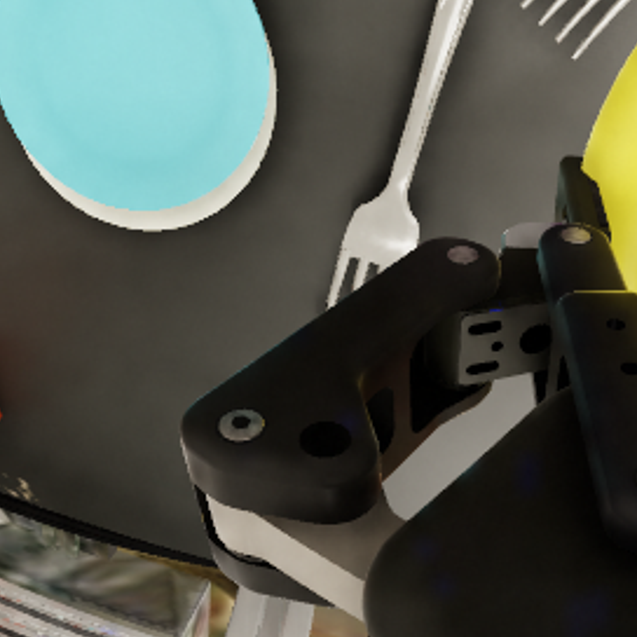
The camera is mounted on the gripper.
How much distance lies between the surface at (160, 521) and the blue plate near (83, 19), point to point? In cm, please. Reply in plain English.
Best guess: 22.5 centimetres.
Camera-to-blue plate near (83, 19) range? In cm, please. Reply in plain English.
Estimated at 23.2 centimetres.
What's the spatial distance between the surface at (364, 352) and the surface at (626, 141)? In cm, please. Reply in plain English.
I'd say 7.2 centimetres.
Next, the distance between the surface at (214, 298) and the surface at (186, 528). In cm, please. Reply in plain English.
Best guess: 12.8 centimetres.
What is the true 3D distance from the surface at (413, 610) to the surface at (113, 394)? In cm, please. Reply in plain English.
That's roughly 26.7 centimetres.
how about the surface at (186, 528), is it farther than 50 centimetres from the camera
no
